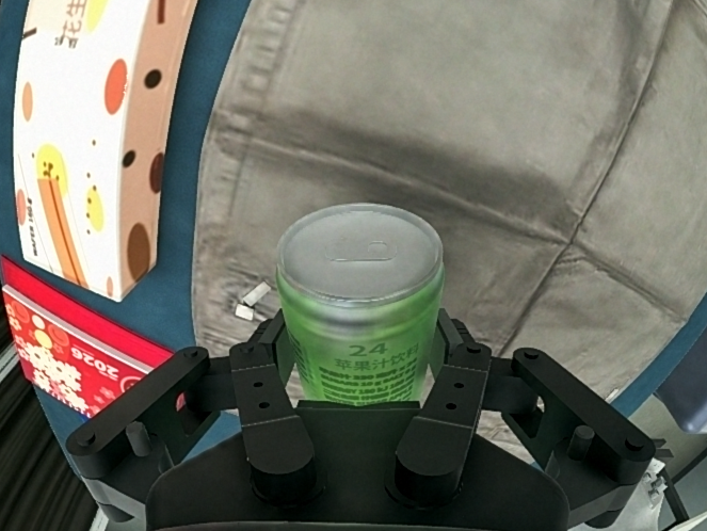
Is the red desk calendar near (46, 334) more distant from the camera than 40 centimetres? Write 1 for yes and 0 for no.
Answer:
0
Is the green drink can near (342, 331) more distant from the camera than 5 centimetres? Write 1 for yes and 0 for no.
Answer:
1
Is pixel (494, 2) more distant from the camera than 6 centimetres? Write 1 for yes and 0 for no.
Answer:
1
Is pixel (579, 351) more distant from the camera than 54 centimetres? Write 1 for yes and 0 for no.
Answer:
0
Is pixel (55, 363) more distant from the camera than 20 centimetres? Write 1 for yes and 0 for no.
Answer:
1
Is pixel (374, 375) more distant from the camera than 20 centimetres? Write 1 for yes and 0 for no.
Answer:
0
